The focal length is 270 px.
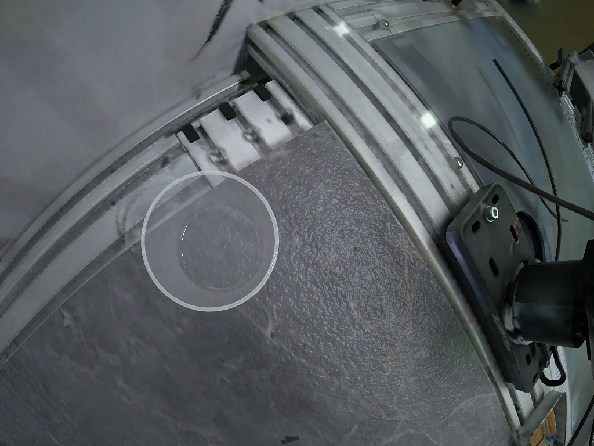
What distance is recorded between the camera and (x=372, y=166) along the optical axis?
0.18m

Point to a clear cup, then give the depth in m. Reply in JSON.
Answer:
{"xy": [211, 268], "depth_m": 0.148}

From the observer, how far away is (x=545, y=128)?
250 millimetres

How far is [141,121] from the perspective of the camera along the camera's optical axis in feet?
0.64

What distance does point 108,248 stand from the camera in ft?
0.52

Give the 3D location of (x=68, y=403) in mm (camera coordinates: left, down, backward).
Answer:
(163, 128, -110)

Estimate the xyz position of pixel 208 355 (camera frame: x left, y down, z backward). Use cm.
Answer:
(5.3, 7.9, -14.1)

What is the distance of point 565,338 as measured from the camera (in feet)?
0.33

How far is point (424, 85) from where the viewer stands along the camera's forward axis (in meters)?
0.20

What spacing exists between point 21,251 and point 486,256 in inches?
15.61

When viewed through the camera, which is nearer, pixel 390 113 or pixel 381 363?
pixel 381 363

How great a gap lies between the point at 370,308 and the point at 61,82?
245 millimetres

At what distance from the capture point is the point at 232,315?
0.485ft

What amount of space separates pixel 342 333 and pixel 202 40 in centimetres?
23.0

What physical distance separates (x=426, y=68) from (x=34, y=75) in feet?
0.99

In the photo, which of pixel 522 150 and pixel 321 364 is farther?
pixel 522 150

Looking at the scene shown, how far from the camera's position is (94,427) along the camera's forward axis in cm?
11.2

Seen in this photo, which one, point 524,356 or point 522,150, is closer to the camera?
point 524,356
